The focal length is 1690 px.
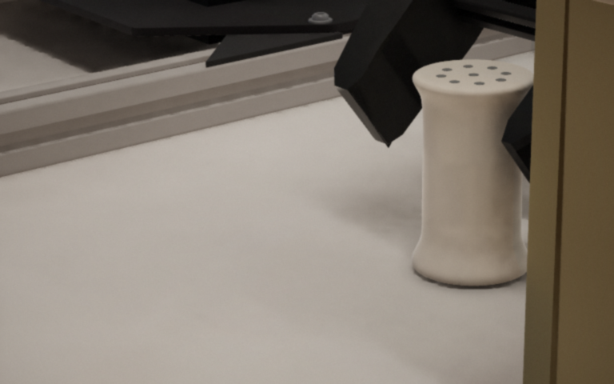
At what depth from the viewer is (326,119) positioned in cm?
54.9

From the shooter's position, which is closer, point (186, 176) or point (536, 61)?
point (536, 61)

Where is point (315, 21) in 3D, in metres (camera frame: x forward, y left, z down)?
(0.568, -0.003, -0.057)

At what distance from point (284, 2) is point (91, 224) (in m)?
0.167

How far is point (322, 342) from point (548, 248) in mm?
83

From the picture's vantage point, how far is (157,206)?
0.472 m

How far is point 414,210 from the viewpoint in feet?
1.527

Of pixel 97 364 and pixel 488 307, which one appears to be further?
pixel 488 307

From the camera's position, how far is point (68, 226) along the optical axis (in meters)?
0.458

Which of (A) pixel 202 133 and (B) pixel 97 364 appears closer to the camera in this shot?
(B) pixel 97 364

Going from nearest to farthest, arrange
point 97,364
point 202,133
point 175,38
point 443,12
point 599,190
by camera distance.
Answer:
point 599,190
point 97,364
point 443,12
point 202,133
point 175,38

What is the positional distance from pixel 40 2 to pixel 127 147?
0.214 meters

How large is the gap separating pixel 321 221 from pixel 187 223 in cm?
3.6

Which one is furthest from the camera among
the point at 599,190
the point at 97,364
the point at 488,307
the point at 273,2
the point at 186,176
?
the point at 273,2

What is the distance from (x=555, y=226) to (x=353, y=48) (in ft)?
0.452

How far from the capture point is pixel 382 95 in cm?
43.8

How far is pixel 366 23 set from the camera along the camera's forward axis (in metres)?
0.441

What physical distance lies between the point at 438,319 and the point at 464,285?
0.020m

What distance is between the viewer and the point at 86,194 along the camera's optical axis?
1.582ft

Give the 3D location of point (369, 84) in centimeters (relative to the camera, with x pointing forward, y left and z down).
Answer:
(43.4, -1.6, -2.8)

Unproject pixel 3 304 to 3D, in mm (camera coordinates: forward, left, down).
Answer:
(407, 73, 27)

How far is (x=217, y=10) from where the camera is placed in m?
0.589

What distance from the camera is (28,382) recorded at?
0.366m
